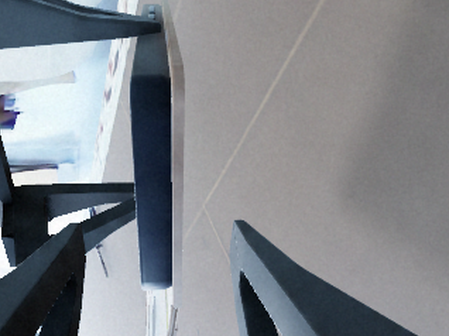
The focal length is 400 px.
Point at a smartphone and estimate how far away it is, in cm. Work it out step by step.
Pixel: (156, 187)
Endpoints: (135, 215), (183, 215)
Size in pixels = 183 - 135 = 48 px
Real size ≈ 1.5 cm
Depth = focal length * real size / size in pixels = 400 * 1.5 / 48 = 12.5 cm
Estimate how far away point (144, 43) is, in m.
0.14
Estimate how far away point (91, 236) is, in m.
0.18
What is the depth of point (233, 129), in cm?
51.9
